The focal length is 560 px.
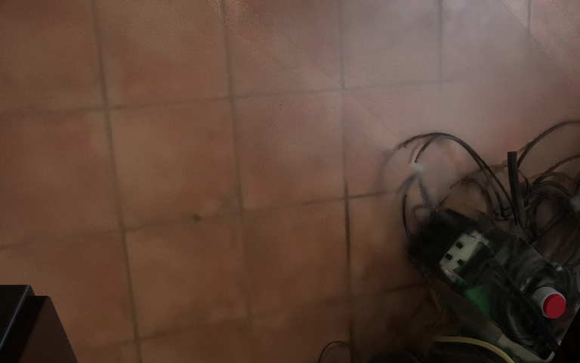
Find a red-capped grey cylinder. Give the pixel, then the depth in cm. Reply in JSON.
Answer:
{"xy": [553, 300], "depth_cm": 148.8}

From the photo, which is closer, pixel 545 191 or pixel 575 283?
pixel 575 283

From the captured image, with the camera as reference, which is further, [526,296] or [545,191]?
[545,191]

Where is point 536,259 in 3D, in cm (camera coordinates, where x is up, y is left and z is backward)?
(-21.4, -67.5, -152.4)

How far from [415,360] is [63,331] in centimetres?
181.8

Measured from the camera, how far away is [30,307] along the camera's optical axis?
0.077m

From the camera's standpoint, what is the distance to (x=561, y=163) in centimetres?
184.3

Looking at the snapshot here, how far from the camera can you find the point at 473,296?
4.847 feet

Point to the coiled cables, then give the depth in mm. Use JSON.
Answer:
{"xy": [519, 211], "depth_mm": 1640}

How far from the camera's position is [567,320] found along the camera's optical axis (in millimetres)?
1594

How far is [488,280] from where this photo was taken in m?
1.486

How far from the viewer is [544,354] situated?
159.9cm

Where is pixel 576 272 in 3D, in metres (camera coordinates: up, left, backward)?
(-0.278, -0.875, -1.701)

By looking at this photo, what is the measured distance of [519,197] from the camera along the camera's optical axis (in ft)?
5.358

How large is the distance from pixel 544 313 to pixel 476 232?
0.903 ft

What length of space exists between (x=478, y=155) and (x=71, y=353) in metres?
1.707

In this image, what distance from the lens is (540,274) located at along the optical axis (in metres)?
1.521

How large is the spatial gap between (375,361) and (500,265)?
1.817 feet
